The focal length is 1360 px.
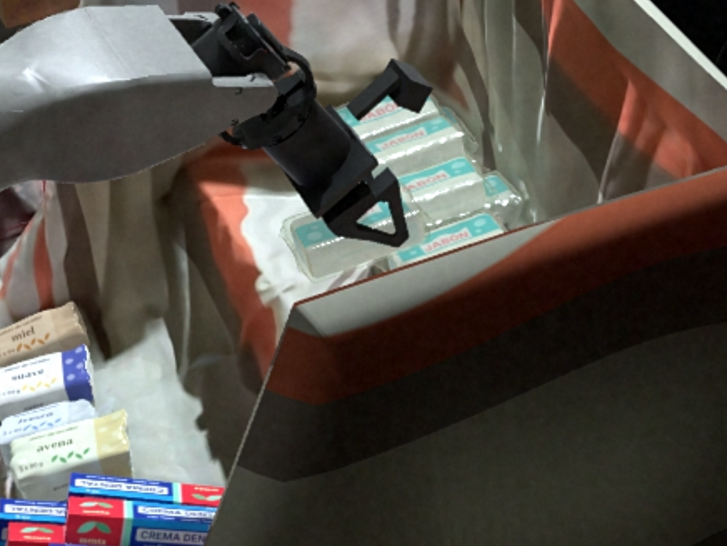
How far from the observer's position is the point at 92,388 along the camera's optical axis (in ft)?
4.37

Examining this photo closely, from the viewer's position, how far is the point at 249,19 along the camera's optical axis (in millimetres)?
1015

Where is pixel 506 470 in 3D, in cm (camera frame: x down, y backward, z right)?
(12.4, -85.8, 9.0)

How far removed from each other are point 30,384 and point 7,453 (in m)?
0.08

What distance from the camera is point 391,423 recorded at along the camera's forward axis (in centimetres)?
79.9

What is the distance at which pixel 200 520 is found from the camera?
1.17 meters

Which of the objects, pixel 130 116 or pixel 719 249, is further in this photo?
pixel 130 116

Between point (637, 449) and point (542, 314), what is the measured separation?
15.8 centimetres

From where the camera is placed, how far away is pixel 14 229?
1.89m

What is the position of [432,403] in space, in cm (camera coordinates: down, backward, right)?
(7.7, -80.1, 4.1)

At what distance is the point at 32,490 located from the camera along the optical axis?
1.23 m

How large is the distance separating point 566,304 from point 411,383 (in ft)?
0.33

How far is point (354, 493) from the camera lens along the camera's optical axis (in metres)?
0.82

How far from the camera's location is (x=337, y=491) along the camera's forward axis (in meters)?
0.82

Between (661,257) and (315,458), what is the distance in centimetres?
23.4

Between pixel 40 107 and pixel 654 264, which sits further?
pixel 40 107

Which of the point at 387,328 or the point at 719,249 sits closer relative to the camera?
the point at 387,328
